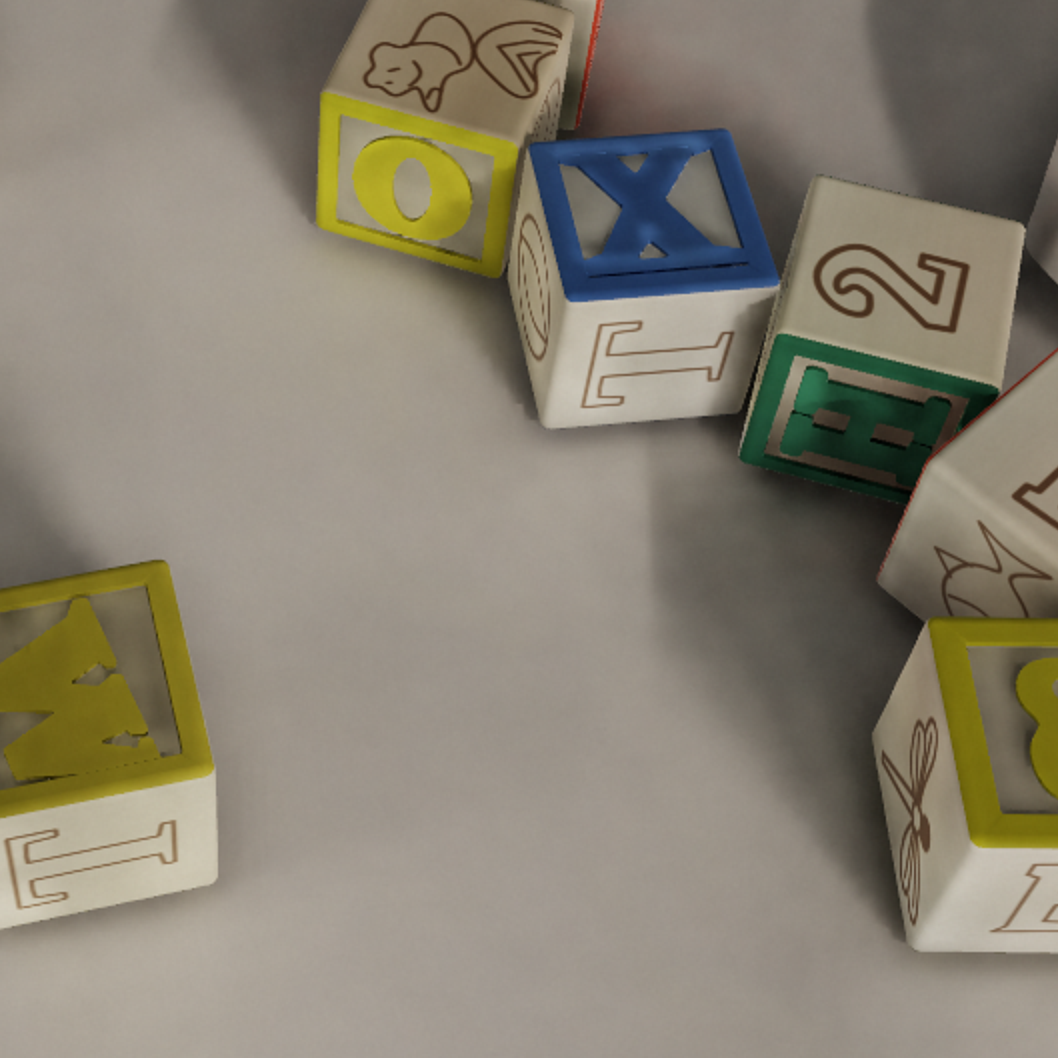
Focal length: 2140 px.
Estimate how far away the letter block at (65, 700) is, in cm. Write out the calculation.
Real size: about 4.1 cm
Endpoints: (41, 580), (106, 905)
Apparent size = sqrt((106 - 41)^2 + (905 - 580)^2) = 331 px
Distance from the camera = focal length * real size / apparent size = 2140 * 4.1 / 331 = 26.5 cm
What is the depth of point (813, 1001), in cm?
25.8
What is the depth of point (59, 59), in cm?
35.5
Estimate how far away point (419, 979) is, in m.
0.258
